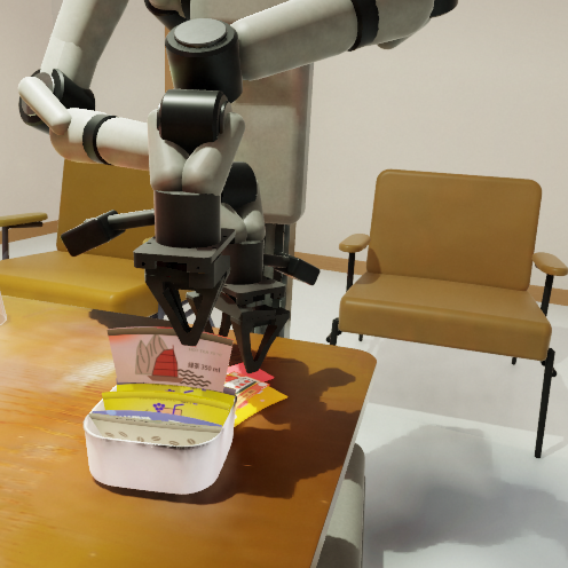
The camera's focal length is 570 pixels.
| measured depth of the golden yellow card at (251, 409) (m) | 0.64 |
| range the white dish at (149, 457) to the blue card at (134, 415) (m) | 0.05 |
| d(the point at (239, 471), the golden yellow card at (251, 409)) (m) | 0.11 |
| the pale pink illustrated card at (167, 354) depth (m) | 0.55 |
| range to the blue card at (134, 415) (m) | 0.52 |
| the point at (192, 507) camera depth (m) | 0.49 |
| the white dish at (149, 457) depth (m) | 0.49 |
